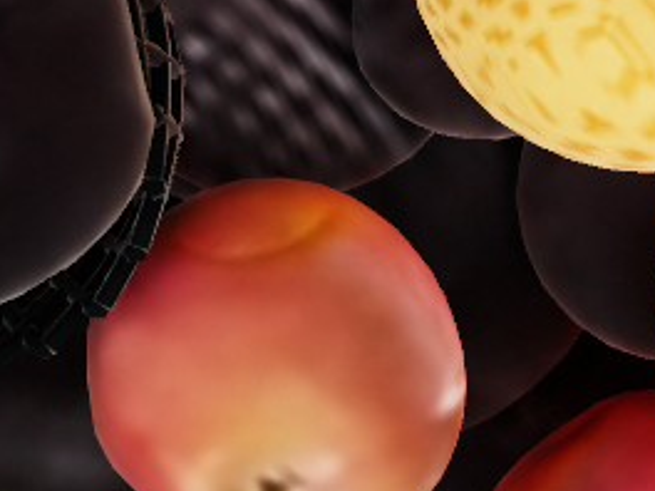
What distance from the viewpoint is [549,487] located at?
361 mm

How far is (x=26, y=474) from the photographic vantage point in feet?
1.391

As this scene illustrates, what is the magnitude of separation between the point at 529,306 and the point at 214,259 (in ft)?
0.311

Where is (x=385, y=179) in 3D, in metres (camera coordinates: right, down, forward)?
(0.013, -0.014, 0.397)

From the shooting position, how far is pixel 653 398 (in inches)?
14.75

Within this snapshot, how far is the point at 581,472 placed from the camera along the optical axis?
0.359 meters

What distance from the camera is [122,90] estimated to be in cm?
28.9

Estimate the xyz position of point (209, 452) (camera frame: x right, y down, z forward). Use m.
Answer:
(-0.021, 0.037, 0.335)

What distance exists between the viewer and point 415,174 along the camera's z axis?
1.302 ft

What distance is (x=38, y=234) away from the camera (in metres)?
0.287

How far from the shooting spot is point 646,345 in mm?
382
